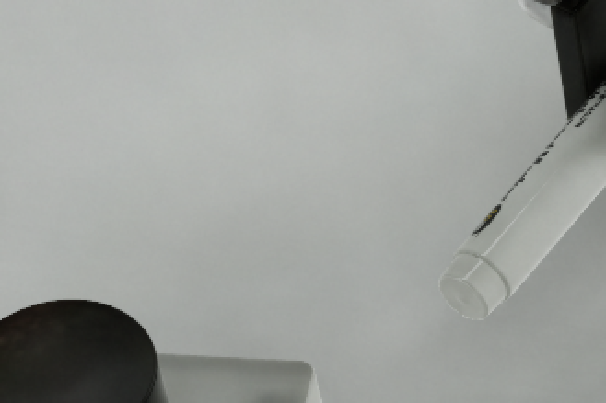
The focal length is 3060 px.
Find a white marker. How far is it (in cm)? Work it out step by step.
Pixel: (524, 241)
Edges: (525, 171), (578, 216)
Span in the image = sqrt((578 - 525)^2 + (216 - 171)^2) = 70 px
True span: about 1.5 cm
Distance from the camera = focal length * true span / span in the image = 3060 * 1.5 / 70 = 65.6 cm
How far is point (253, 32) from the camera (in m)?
0.751
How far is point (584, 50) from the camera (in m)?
0.652
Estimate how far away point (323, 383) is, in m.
0.670
